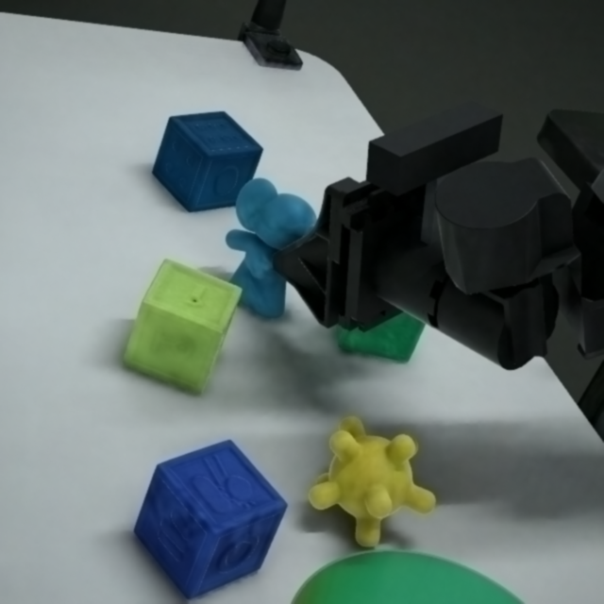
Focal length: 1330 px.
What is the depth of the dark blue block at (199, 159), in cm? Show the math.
True size ≈ 7.5 cm
Endpoints: (160, 146), (253, 177)
Size in the image = √((253 - 160)² + (177 - 146)²) = 98 px
Depth = focal length · true size / size in the image = 1330 · 7.5 / 98 = 101.8 cm
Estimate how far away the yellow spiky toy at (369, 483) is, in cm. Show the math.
True size ≈ 6.5 cm
Endpoints: (329, 468), (433, 508)
Size in the image = √((433 - 329)² + (508 - 468)²) = 111 px
Depth = focal length · true size / size in the image = 1330 · 6.5 / 111 = 77.9 cm
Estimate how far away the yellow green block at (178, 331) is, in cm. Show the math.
True size ≈ 7.4 cm
Endpoints: (160, 379), (201, 272)
Size in the image = √((201 - 160)² + (379 - 272)²) = 115 px
Depth = focal length · true size / size in the image = 1330 · 7.4 / 115 = 85.6 cm
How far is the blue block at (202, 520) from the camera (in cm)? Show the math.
True size ≈ 7.4 cm
Endpoints: (155, 559), (261, 474)
Size in the image = √((261 - 155)² + (559 - 474)²) = 136 px
Depth = focal length · true size / size in the image = 1330 · 7.4 / 136 = 72.4 cm
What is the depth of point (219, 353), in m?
0.892
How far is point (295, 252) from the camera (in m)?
0.891
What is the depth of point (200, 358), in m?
0.835
